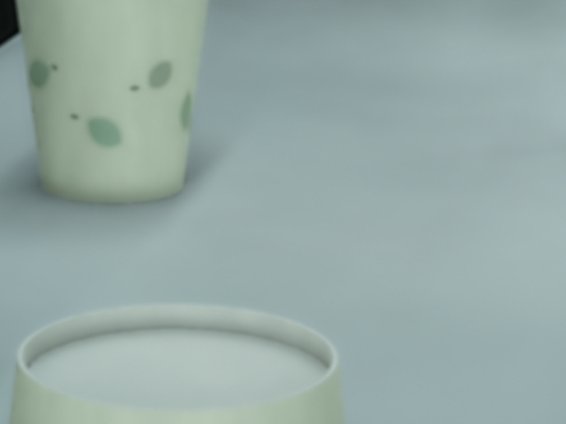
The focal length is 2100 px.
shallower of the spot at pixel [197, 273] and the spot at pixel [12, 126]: The spot at pixel [197, 273].
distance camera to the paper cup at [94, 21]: 71.3 cm.
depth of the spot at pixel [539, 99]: 92.0 cm.
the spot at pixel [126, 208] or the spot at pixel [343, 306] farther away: The spot at pixel [126, 208].
